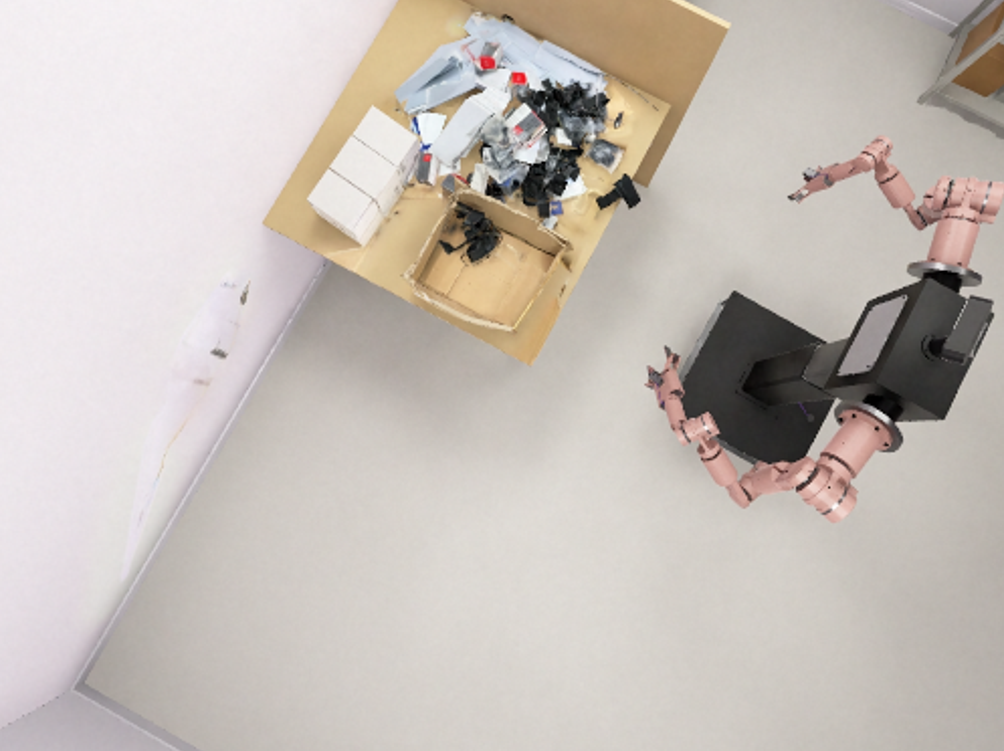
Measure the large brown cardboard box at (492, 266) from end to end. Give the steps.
Real size ≈ 42.0 cm
Endpoints: (430, 232), (539, 293)
Apparent size = √((539 - 430)² + (293 - 232)²) = 125 px
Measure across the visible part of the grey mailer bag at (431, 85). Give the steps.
Real size ≈ 24.3 cm
Endpoints: (402, 107), (457, 66)
Apparent size = √((457 - 402)² + (107 - 66)²) = 69 px
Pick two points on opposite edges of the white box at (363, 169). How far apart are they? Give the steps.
Real size ≈ 20.5 cm
Endpoints: (339, 151), (391, 190)
Apparent size = √((391 - 339)² + (190 - 151)²) = 65 px
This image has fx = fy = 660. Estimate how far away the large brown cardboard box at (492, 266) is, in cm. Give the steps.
Depth = focal length × real size / apparent size = 660 × 42.0 / 125 = 221.8 cm
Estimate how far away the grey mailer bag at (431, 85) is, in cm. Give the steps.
Depth = focal length × real size / apparent size = 660 × 24.3 / 69 = 232.4 cm
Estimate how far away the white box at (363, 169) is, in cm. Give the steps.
Depth = focal length × real size / apparent size = 660 × 20.5 / 65 = 208.2 cm
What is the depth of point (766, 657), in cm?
284.9
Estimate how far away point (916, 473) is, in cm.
296.8
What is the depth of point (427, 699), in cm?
280.0
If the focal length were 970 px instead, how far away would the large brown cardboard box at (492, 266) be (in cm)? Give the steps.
Depth = focal length × real size / apparent size = 970 × 42.0 / 125 = 325.9 cm
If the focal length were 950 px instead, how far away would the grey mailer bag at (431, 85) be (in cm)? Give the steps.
Depth = focal length × real size / apparent size = 950 × 24.3 / 69 = 334.6 cm
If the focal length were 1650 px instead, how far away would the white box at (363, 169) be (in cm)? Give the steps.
Depth = focal length × real size / apparent size = 1650 × 20.5 / 65 = 520.4 cm
